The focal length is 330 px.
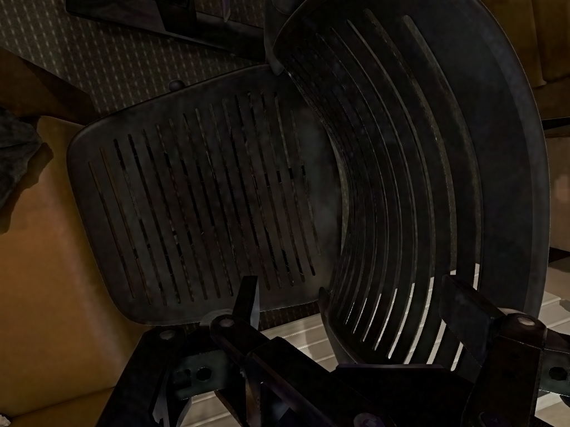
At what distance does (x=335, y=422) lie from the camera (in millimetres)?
67

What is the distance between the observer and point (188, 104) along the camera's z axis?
1.943 ft

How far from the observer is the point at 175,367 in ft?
0.33

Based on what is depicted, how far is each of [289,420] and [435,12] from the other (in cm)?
30.1

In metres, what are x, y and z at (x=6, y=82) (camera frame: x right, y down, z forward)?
(-0.432, -0.204, 0.508)

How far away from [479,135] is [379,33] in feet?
0.43

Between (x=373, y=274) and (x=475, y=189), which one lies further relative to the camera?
(x=475, y=189)

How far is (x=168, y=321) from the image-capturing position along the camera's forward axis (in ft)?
2.11

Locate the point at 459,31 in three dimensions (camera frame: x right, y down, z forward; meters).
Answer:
(0.138, -0.143, 0.259)

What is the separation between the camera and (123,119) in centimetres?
57.3

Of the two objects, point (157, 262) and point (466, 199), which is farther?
point (157, 262)

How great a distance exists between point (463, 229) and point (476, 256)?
1.16 meters

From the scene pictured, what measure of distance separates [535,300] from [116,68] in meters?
1.13

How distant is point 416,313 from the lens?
403 mm

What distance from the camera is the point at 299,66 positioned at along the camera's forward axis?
45.0 cm

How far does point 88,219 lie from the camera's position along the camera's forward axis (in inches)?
23.76

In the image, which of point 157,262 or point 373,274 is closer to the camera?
point 373,274
